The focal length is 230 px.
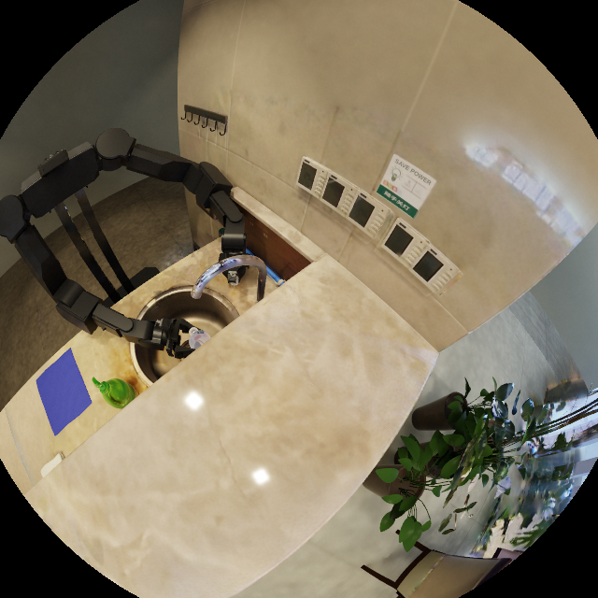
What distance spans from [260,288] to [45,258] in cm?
69.2

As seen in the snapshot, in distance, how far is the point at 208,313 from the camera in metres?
0.869

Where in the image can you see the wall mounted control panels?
(341, 196)

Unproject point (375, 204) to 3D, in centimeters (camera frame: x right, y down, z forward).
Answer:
(16.6, -20.7, 46.2)

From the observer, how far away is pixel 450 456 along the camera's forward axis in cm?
88.8

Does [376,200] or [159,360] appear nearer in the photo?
[376,200]

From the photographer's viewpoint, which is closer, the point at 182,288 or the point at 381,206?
the point at 381,206

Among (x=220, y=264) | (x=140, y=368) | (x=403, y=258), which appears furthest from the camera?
(x=140, y=368)

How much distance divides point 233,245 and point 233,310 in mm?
223

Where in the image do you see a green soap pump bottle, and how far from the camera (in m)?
(118,393), 0.449 m

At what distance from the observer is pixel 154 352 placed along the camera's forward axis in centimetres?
74.7

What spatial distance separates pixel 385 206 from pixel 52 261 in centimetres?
95.0

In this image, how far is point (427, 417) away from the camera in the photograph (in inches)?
50.04

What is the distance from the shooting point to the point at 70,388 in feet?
1.532

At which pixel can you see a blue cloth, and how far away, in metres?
(61, 377), 0.469 metres

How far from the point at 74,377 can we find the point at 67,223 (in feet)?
1.812

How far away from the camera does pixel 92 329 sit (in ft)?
1.709

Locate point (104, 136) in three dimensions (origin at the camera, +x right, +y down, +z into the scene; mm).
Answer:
(-598, -498, 410)

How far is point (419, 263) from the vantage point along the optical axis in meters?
0.467

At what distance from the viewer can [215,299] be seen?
30.80 inches

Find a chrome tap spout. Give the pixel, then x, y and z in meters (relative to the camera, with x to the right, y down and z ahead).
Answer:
[242, 262], at (-0.116, -0.076, 0.467)
